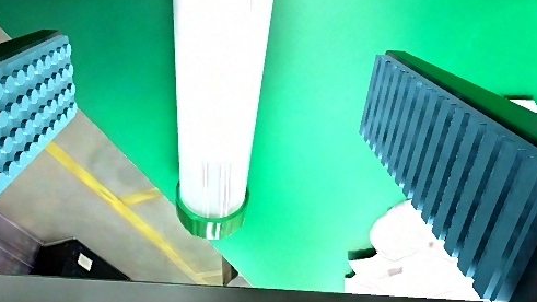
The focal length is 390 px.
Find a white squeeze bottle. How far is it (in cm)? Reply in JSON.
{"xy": [205, 3], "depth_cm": 15.2}
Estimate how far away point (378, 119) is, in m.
0.095
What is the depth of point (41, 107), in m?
0.086
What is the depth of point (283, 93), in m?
0.236
